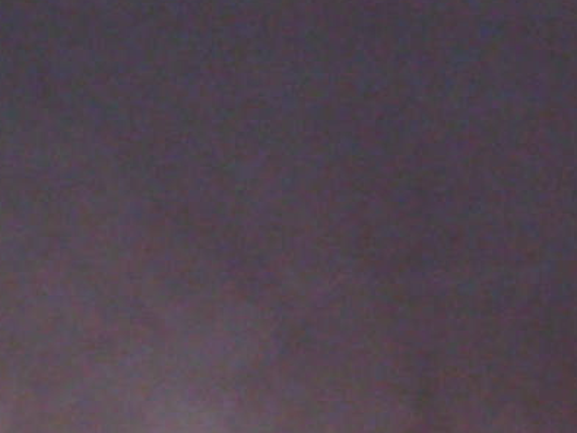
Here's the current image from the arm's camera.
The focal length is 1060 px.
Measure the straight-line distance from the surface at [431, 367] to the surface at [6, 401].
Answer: 27 mm
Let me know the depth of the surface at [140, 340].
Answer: 61 mm
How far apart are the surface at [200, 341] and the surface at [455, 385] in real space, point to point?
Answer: 16 mm
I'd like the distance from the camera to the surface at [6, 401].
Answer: 67 mm
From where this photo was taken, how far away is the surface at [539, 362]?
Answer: 61 mm
